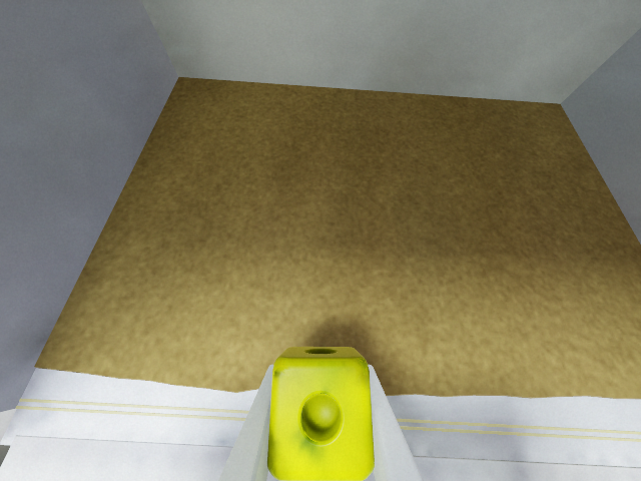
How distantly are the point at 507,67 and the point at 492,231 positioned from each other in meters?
0.19

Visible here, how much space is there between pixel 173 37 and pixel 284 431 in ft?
1.15

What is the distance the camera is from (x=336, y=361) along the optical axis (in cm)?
8.4

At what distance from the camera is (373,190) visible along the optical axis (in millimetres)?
213

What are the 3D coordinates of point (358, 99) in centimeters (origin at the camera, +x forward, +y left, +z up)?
(26.6, -4.5, 16.8)

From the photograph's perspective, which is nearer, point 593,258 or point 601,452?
point 601,452

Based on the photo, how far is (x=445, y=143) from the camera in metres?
0.24

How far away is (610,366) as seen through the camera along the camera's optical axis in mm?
159

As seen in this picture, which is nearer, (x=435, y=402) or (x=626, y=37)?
(x=435, y=402)

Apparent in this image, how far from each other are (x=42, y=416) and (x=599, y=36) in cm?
54.4

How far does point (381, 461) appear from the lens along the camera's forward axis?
0.221ft

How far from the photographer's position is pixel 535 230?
202 mm

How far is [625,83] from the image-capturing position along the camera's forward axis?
0.714 ft

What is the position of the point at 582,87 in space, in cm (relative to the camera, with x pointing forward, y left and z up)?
(25.4, -29.8, 17.4)

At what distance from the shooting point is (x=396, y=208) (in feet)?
0.68

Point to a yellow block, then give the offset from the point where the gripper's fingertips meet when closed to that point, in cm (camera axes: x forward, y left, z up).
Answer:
(311,438), offset (-2.8, 0.3, -0.3)

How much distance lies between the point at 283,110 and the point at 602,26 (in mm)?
314

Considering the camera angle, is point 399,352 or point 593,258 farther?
point 593,258
